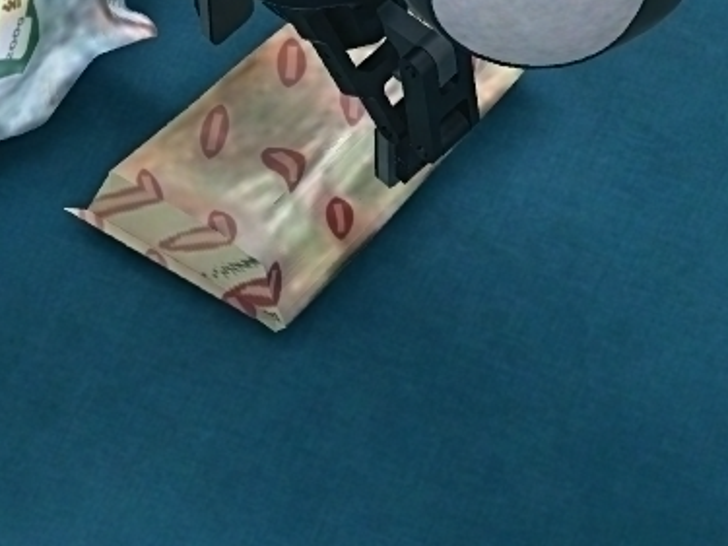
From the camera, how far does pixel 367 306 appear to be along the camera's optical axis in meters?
1.778

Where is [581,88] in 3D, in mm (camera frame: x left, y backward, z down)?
(-85, -1826, -72)

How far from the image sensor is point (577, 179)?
1805 millimetres

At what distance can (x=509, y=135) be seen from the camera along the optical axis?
181.6cm

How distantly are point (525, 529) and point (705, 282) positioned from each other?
4.98 inches

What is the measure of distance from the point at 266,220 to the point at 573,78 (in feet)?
0.496

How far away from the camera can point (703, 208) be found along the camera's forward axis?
1.798m

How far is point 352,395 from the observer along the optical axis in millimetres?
1759

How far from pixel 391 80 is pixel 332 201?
52 mm

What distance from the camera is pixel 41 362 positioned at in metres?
1.767

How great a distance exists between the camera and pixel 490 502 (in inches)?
68.32

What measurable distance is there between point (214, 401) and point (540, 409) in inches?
4.83

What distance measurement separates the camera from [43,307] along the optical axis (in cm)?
177.9

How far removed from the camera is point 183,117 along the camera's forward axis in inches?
70.13

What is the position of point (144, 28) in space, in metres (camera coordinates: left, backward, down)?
(0.085, -1.798, -0.094)

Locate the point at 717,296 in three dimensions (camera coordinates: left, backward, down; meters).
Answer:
(-0.134, -1.779, 0.009)
